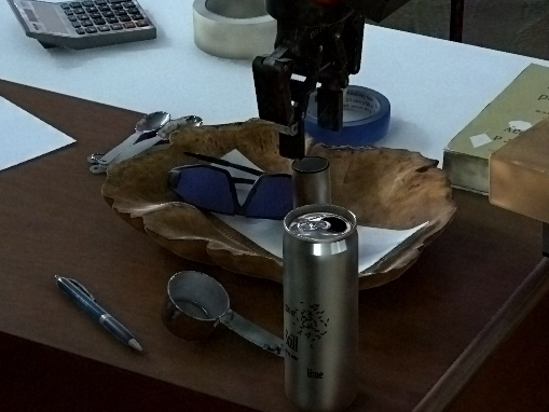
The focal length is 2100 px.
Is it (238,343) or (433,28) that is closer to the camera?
(238,343)

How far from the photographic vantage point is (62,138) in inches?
79.66

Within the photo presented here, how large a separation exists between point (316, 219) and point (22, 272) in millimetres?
349

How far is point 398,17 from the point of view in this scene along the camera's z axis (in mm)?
3268

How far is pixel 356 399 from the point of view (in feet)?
5.340

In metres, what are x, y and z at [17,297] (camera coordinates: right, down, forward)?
(-0.217, 0.077, 1.770)

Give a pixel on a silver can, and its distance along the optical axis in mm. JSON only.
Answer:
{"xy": [313, 376], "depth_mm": 1588}

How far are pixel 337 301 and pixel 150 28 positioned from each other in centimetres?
73.4

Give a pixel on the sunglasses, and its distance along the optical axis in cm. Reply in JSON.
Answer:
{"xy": [269, 194], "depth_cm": 183.8}

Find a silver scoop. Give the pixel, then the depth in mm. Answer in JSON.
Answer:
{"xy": [203, 304], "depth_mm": 1729}

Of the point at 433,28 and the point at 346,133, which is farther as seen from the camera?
the point at 433,28

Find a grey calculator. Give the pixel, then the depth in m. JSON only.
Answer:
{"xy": [78, 24], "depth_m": 2.223}

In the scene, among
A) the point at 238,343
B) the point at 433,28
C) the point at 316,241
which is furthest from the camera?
the point at 433,28

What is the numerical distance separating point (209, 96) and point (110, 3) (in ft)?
0.769

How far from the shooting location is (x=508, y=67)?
2.153m

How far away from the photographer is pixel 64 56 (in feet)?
7.203

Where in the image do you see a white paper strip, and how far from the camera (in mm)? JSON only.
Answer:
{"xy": [383, 244], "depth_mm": 1790}

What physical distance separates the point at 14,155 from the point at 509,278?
0.507 metres

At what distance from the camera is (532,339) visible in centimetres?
176.2

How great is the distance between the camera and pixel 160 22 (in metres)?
2.270

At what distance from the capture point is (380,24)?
3248 mm

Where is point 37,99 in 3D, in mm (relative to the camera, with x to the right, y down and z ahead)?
(-239, -107, 2105)
